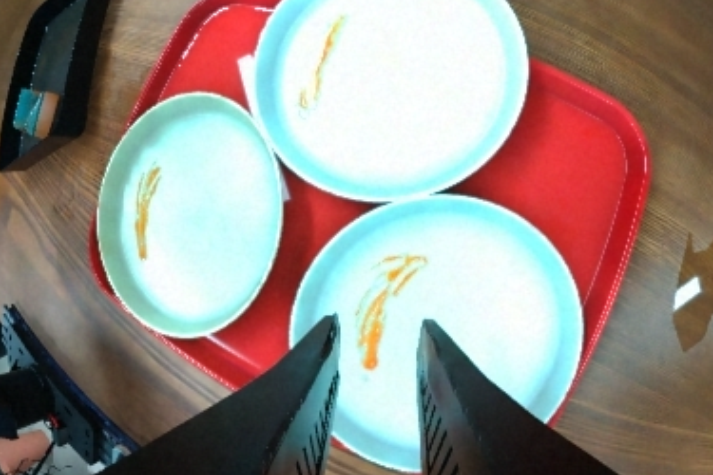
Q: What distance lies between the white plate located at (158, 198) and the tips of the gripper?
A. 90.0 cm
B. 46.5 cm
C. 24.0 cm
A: C. 24.0 cm
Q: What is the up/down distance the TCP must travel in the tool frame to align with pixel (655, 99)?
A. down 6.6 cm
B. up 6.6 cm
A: B. up 6.6 cm
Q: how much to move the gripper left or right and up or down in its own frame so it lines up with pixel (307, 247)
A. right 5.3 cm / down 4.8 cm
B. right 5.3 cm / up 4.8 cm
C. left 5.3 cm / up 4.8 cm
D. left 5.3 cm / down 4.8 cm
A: D. left 5.3 cm / down 4.8 cm
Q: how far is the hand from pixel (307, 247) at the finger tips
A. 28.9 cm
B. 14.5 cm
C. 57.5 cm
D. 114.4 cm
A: B. 14.5 cm
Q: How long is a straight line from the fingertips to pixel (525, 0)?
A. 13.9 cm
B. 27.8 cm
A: B. 27.8 cm
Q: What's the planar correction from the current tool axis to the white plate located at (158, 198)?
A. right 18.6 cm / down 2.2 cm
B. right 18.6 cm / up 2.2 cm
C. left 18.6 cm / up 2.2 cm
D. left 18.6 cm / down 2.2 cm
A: D. left 18.6 cm / down 2.2 cm
